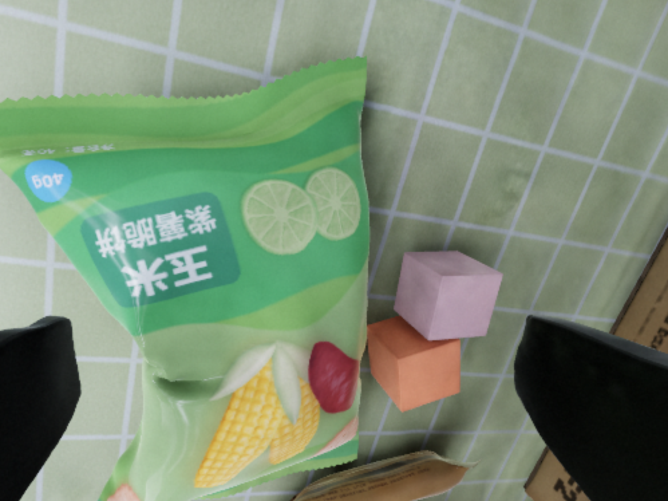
**Question:** So how far away from us is the light pink cube at (457,288) in this picture (millimeters)? Number only.
**Answer:** 210

**Question:** What's the depth to the brown wrapped snack bar at (344,496) (millimeters)? Number only.
**Answer:** 236

**Question:** Which of the spot at pixel (272,160) and the orange cube at (402,363) is at the front, depth-wise?
**Answer:** spot at pixel (272,160)

**Question:** Depth of the spot at pixel (657,340) minus depth of the spot at pixel (411,79) (millimeters)? Number only.
**Answer:** 90

**Question:** What is the distance between the camera and the spot at pixel (565,367) (millimeters)? Number only.
**Answer:** 87

